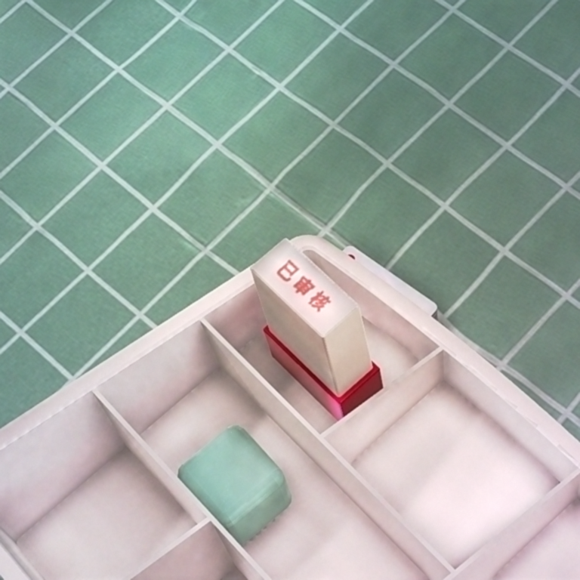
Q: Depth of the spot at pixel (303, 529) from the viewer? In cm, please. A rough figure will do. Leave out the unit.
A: 47
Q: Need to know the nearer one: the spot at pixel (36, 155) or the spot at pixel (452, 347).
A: spot at pixel (452, 347)
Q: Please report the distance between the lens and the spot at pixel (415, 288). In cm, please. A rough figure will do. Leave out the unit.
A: 71
